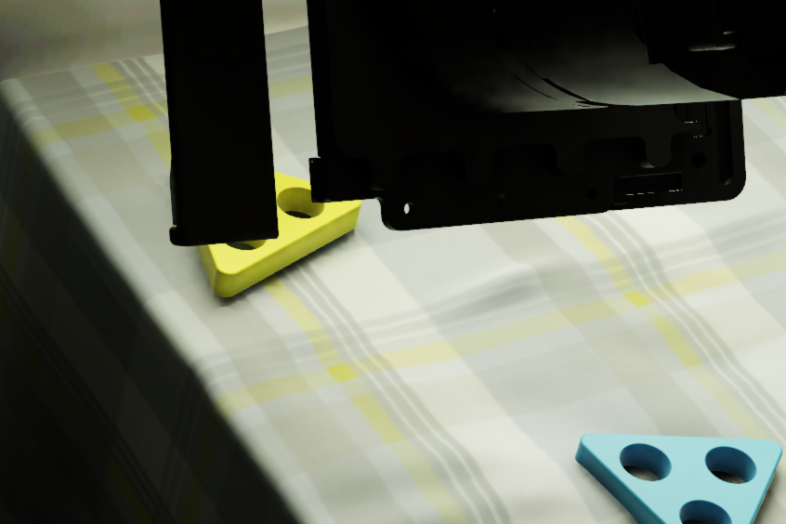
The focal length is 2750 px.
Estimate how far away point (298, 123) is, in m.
0.767
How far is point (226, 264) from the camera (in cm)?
70.2
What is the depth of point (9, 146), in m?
0.759
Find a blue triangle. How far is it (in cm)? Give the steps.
Pixel: (676, 491)
Edge pixels: (578, 445), (753, 522)
Apparent size = √((753 − 578)² + (522 − 445)²) = 191 px
Physical size ≈ 4.6 cm
Distance from the camera = focal length × physical size ÷ apparent size = 2750 × 4.6 ÷ 191 = 66.2 cm
